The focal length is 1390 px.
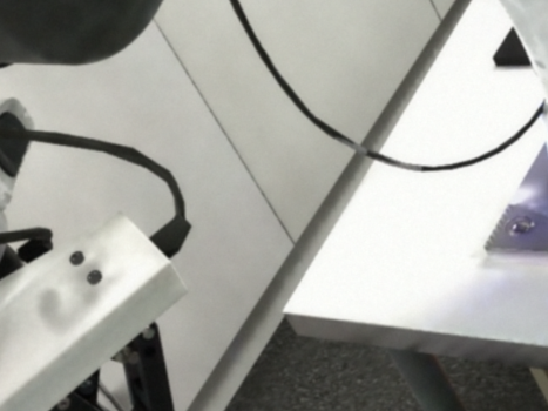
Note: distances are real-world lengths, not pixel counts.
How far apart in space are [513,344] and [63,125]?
1044 millimetres

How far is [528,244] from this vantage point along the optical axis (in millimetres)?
1129

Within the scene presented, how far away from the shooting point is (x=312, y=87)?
241.4cm

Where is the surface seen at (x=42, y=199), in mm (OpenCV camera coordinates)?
(-329, -9, 1957)

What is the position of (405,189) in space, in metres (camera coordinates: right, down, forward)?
(0.120, -0.015, 1.287)

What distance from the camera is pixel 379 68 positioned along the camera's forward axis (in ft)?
8.395

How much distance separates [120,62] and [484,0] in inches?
29.40

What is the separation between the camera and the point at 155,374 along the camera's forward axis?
2.015ft

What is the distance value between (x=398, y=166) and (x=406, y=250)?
0.678 feet

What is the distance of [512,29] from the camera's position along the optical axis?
1380 mm

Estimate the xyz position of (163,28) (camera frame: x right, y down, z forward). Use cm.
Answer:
(-17.0, -27.3, 213.5)

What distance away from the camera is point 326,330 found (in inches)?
48.07

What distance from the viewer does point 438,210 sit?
4.076 ft

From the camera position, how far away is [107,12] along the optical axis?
0.474m

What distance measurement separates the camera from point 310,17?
2403 mm
